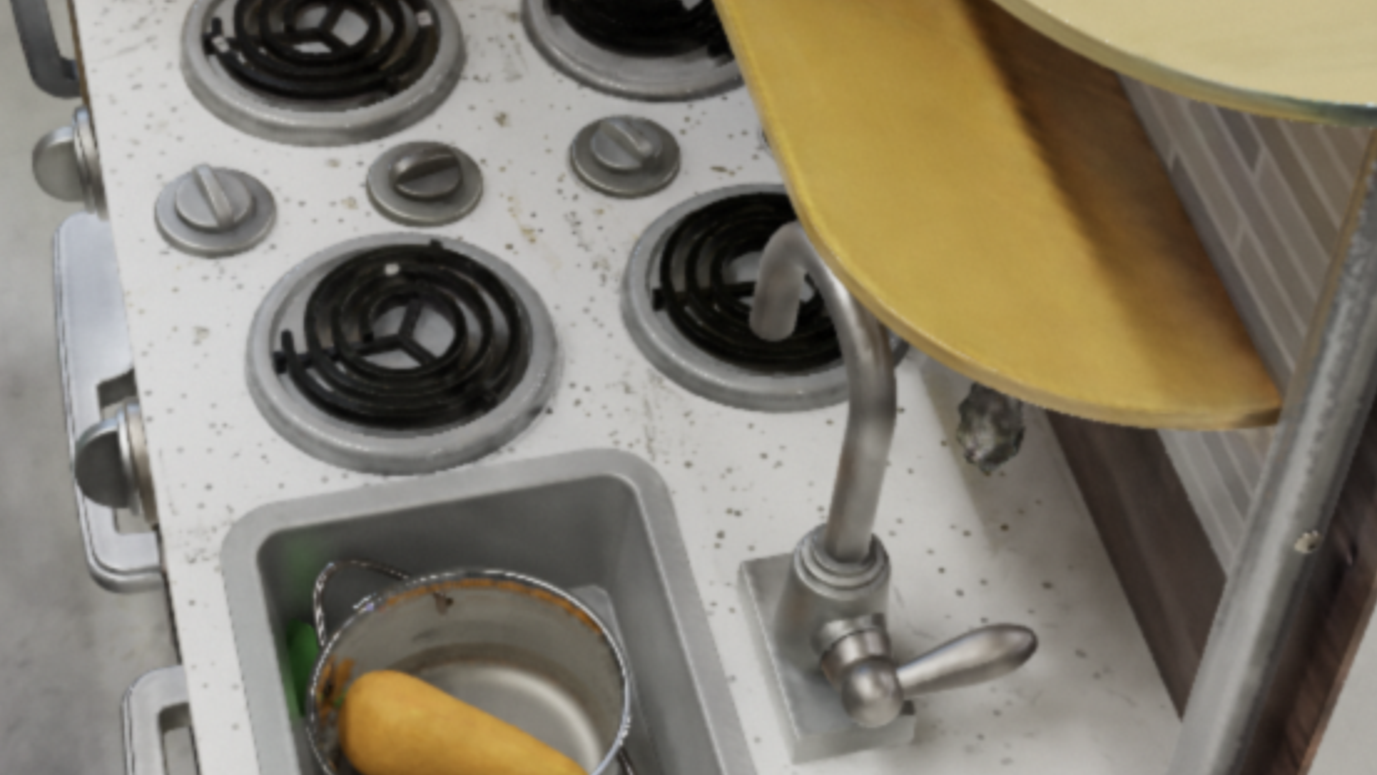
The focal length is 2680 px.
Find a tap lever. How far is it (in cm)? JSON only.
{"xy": [872, 696], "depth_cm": 102.4}
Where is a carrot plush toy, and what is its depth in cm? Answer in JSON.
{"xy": [474, 743], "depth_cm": 108.9}
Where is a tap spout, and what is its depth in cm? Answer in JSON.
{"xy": [783, 300], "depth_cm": 103.0}
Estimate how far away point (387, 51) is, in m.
1.276
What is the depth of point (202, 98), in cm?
126.3
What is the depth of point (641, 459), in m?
1.150
